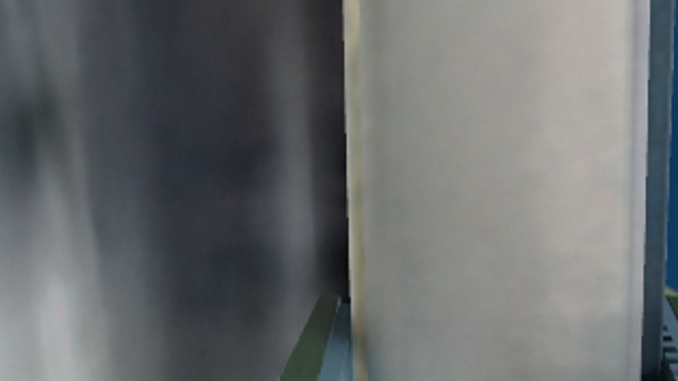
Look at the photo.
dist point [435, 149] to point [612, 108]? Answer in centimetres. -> 2.4
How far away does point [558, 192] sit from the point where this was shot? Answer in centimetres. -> 15.2
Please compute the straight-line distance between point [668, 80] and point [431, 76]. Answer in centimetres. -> 3.1
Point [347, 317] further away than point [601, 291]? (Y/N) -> Y
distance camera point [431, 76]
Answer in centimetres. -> 15.6
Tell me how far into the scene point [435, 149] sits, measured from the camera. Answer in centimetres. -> 15.7
